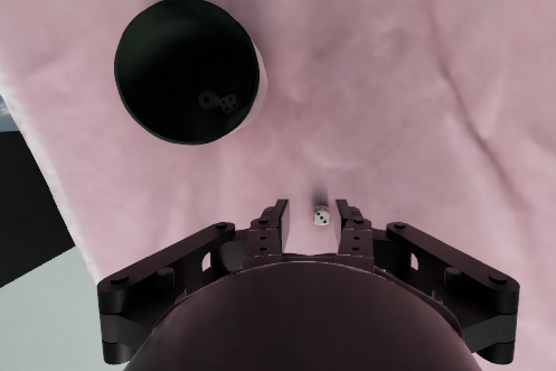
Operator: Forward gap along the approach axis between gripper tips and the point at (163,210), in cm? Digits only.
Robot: 5.0
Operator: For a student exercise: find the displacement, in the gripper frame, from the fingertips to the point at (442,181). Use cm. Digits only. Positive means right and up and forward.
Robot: (+10.2, +1.0, +5.4)
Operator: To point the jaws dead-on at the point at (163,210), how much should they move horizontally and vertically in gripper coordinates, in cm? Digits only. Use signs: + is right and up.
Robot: (-11.6, -1.2)
